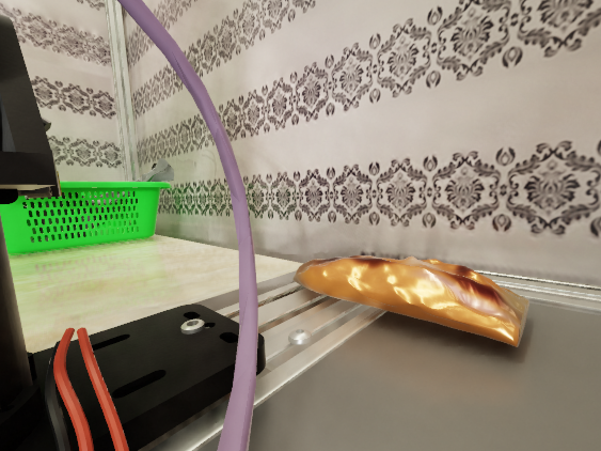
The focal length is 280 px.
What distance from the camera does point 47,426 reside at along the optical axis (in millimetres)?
75

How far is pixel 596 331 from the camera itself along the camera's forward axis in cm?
14.1

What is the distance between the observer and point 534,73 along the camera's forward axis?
0.21 m

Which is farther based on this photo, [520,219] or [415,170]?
[415,170]

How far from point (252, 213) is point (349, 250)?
7.71 inches

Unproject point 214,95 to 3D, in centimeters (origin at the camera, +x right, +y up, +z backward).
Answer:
(-15.7, 23.5, -51.5)

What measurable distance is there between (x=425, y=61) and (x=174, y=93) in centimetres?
54.4

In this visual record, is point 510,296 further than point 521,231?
No

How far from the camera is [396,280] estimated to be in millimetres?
154

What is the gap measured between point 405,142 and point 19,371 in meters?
0.30

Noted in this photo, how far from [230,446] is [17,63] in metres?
0.12

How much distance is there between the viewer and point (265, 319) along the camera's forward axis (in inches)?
6.73

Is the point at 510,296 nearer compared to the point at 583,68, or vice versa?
the point at 510,296

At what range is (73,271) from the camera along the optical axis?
294 mm

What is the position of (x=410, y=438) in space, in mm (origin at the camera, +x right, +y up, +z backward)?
(34, -66, -85)

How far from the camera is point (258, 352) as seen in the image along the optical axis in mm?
108

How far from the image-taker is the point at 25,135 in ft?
0.25
